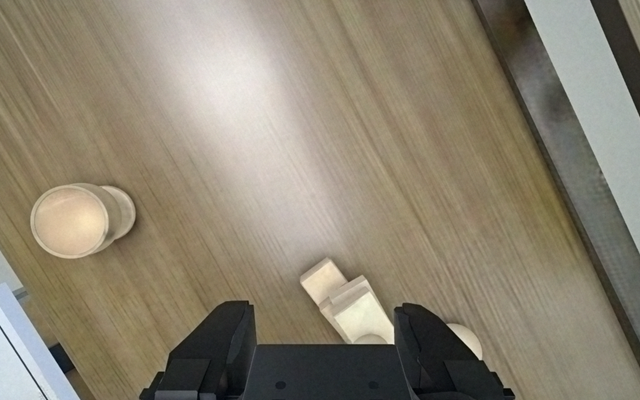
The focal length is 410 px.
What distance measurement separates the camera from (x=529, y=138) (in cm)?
34.1

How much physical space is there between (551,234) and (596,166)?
0.070 meters

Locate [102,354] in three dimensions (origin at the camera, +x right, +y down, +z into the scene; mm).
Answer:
(-170, 120, 317)

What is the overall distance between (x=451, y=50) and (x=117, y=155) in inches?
10.86

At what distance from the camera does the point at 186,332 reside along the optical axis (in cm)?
32.3

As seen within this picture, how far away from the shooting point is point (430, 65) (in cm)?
32.9

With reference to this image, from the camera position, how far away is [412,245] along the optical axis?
337mm

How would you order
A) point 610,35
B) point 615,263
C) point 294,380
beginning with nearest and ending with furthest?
point 294,380, point 610,35, point 615,263

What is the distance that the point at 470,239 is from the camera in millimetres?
342

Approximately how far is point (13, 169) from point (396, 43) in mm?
307

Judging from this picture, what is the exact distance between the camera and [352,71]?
0.323 meters

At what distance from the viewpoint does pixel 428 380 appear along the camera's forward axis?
106 mm

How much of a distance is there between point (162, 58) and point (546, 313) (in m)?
0.381

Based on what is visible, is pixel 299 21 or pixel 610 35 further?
pixel 299 21

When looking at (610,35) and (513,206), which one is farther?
(513,206)

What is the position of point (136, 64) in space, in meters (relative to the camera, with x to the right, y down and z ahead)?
(-0.138, -0.102, 0.306)

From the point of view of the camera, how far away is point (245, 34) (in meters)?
0.313
